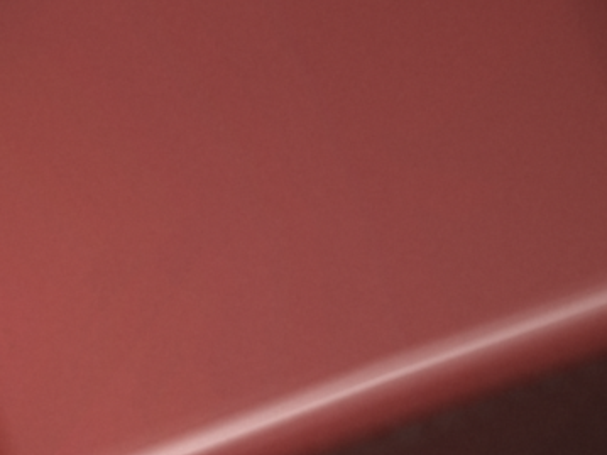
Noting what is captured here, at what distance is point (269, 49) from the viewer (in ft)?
1.752

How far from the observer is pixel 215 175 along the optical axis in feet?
1.729

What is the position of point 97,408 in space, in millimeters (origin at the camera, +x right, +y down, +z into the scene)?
(-23, 20, 515)

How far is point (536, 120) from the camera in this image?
53.0cm

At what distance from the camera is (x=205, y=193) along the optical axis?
52.6 cm

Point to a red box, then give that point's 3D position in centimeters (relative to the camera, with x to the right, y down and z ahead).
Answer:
[533, 318], at (2.6, 1.0, 51.9)

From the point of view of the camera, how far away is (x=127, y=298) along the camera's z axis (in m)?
0.521

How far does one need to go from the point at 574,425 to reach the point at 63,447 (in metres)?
0.065

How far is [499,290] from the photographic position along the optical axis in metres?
0.521

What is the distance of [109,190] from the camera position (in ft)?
1.727

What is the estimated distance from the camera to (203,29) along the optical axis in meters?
0.535

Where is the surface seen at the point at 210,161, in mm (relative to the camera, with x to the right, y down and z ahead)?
(-11, -8, 528)

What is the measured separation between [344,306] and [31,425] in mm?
38
